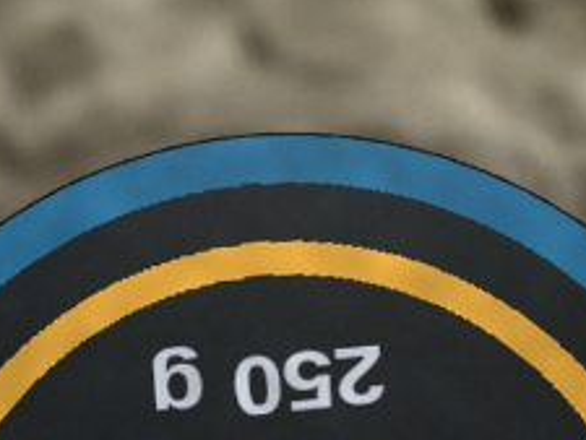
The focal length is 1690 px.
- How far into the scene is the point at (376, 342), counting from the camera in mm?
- 146 mm
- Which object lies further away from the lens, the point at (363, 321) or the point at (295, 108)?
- The point at (295, 108)
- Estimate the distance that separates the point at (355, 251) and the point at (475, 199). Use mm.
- 12 mm
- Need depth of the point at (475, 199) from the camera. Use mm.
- 149 mm
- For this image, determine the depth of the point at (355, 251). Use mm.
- 148 mm
